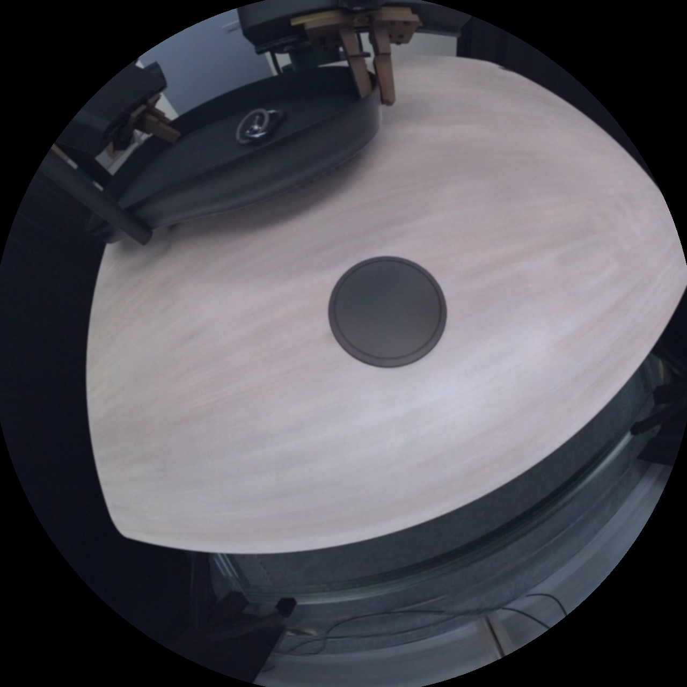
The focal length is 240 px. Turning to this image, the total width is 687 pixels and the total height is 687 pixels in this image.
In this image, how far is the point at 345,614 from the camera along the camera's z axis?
19.62 inches

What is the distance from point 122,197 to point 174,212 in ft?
0.643

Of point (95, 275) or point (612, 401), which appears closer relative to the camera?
point (612, 401)

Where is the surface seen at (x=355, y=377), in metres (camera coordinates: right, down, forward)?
(0.004, 0.013, 0.093)

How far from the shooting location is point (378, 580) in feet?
1.659

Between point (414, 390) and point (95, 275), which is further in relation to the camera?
point (95, 275)

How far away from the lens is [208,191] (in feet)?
0.283

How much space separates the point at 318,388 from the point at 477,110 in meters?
0.286

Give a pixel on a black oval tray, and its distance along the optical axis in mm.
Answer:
[214, 180], 80 mm

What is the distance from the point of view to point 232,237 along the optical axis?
12.4cm

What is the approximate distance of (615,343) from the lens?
0.072m

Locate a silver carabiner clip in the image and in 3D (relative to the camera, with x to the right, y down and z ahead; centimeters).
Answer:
[280, 117], at (-4.5, -16.0, 11.5)

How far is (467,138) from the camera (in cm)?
12.0

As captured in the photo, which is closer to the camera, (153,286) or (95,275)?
(153,286)

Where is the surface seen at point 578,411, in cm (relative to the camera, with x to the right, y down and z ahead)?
(10.8, 3.1, 7.1)

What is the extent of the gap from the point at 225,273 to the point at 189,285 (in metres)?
0.028

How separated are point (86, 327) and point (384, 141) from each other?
4.762ft

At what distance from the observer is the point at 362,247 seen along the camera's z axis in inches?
4.21

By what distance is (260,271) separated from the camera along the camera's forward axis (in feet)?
0.372

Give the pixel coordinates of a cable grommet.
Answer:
[391, 320]
